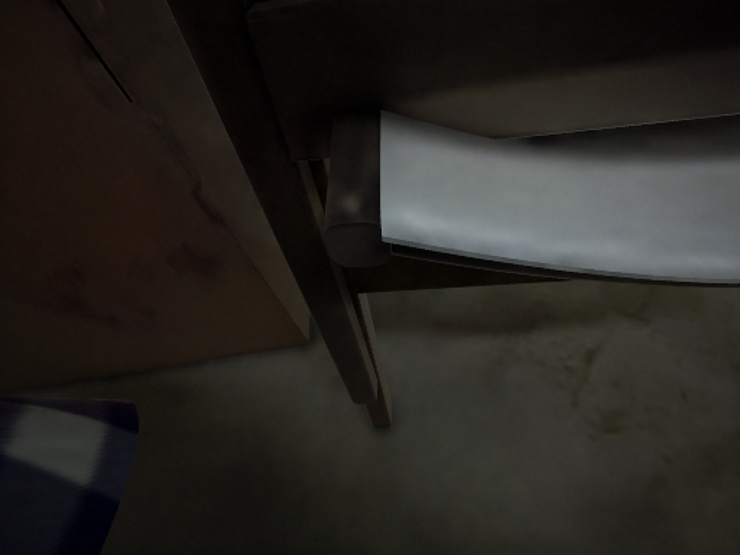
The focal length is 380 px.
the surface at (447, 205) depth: 5 inches
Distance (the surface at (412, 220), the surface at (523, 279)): 7 inches
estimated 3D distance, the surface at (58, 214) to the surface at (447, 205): 14 inches
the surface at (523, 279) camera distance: 11 inches
